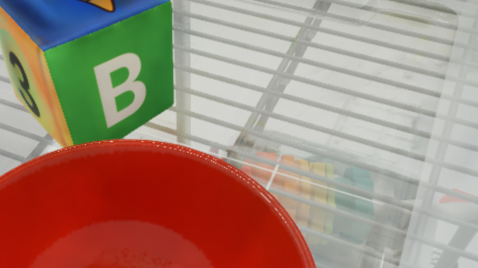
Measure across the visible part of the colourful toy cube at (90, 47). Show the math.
Actual span ≈ 9.9 cm
Opposite edges: (6, 69), (172, 27)
Span in the image = √((172 - 6)² + (69 - 27)²) = 171 px
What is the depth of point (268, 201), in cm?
24.1
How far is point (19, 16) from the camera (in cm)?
29.7
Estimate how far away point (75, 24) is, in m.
0.286
